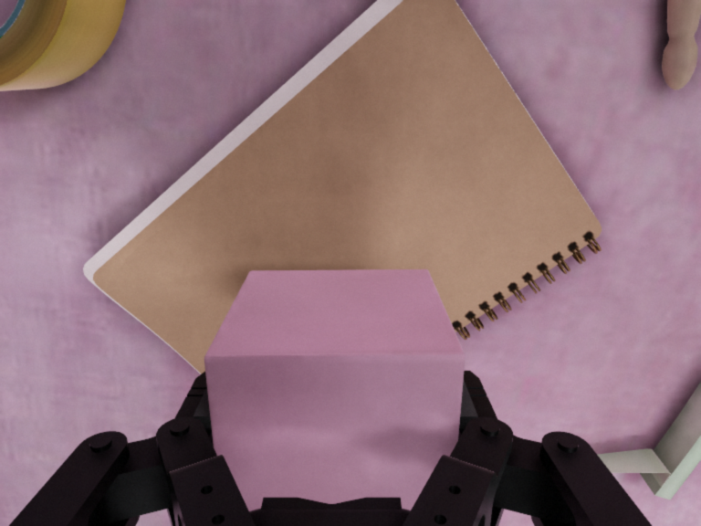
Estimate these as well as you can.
The brown spiral notebook near [417, 117]: still ahead of the fingertips after they advance 40 millimetres in the direction they face? True or false?

true

Which way and how far, on each of its three axes, should the hand travel to reach the wooden drumstick?

right: 142 millimetres, up: 107 millimetres, forward: 73 millimetres

what in-plane offset gets the end effector aligned with the pale green bar in the wrist cam view

right: 182 millimetres, down: 94 millimetres

On which side, left or right, of the fingers is the brown spiral notebook near [417, 117]?

right

how far should the hand go to the side and up or down to be in front of the bent pale strip near [618, 464]

right: 156 millimetres, down: 105 millimetres

Determine if the end effector, advanced 120 millimetres along its pointing direction, would still be short of the pale green bar. True or false?

false

From what the wrist cam shows, up or down to be dead-on the brown spiral notebook near [417, 117]?

up

How much approach distance remains between the fingertips and the bent pale strip near [618, 464]?

80 millimetres

